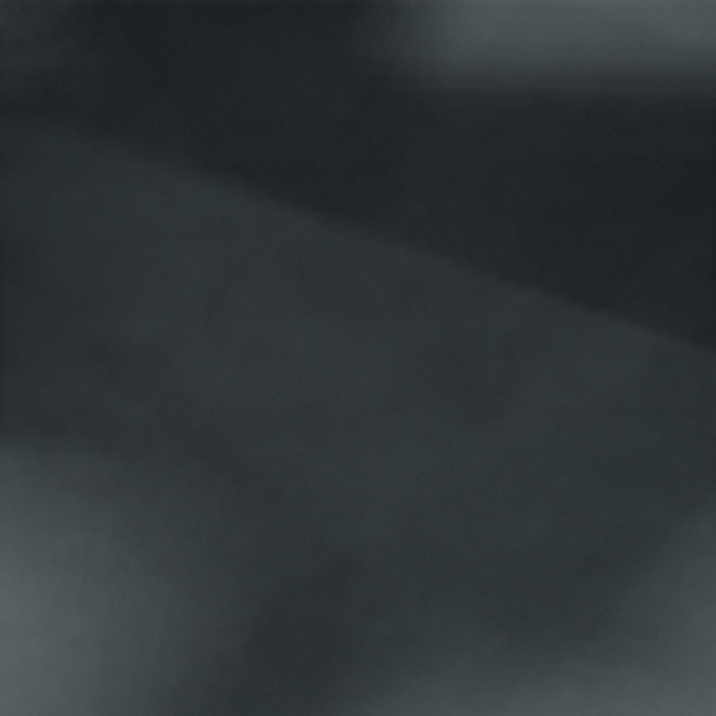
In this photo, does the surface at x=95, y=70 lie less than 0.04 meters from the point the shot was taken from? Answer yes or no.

No

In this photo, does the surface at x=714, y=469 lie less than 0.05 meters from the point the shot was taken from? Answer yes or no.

No

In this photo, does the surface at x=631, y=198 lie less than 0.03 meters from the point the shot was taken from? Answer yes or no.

No

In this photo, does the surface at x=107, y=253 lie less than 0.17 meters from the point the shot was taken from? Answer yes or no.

Yes

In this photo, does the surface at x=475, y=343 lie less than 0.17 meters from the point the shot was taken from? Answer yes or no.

Yes

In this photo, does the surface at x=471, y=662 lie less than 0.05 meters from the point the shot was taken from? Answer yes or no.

No

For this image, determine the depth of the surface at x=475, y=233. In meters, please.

Around 0.075 meters

